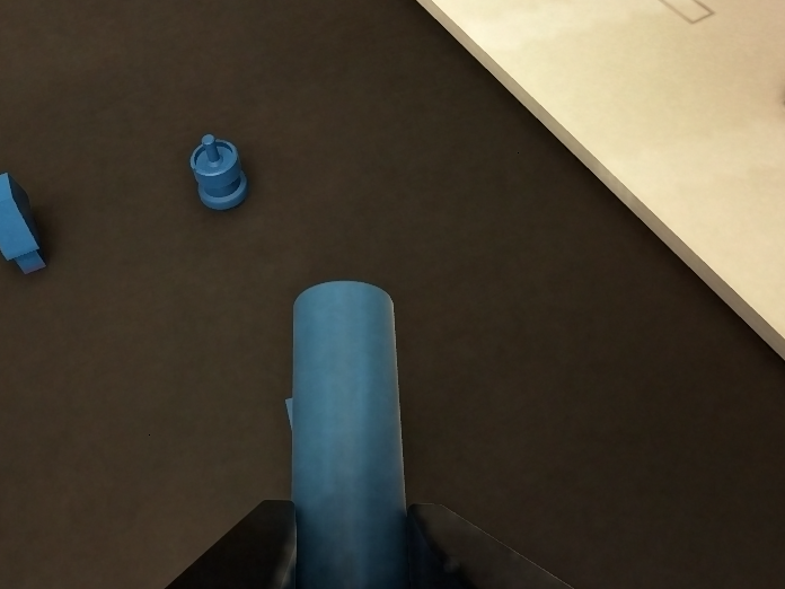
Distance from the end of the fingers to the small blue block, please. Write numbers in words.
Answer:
One hundred fifty-four millimetres
